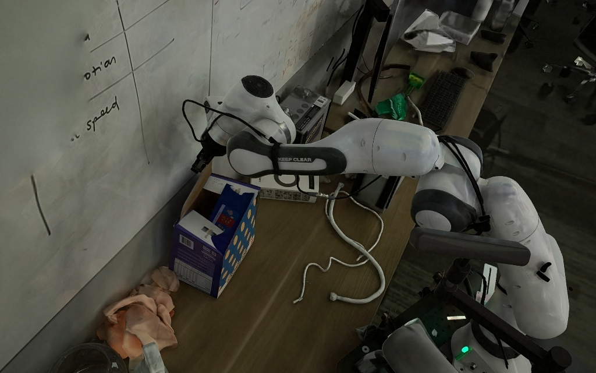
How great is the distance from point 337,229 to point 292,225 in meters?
0.153

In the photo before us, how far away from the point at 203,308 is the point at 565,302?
930 mm

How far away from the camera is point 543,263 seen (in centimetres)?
103.1

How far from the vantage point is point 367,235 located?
69.78 inches

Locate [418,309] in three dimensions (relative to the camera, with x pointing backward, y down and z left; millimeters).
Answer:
(-1495, 351, -344)

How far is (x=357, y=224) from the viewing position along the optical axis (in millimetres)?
1797

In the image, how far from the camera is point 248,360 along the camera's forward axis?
4.635 feet

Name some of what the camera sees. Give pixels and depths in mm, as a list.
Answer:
- open cardboard box (197, 247): 1389 mm
- computer monitor (407, 14): 2233 mm
- crumpled peach cloth (144, 319): 1336 mm
- white rope (338, 230): 1741 mm

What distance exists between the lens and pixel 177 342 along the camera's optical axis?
4.644ft

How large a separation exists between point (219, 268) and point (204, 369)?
0.267 m

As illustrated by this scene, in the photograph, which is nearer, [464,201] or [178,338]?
[464,201]

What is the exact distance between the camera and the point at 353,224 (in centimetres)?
179.4

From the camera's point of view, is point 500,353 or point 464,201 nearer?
point 464,201

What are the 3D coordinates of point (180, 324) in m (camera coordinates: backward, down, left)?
(-1.450, 0.384, 0.327)

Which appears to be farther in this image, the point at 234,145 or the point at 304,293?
the point at 304,293

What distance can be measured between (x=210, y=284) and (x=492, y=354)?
29.99 inches

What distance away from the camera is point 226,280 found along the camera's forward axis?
151.6 cm

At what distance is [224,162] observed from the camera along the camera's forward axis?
5.564ft
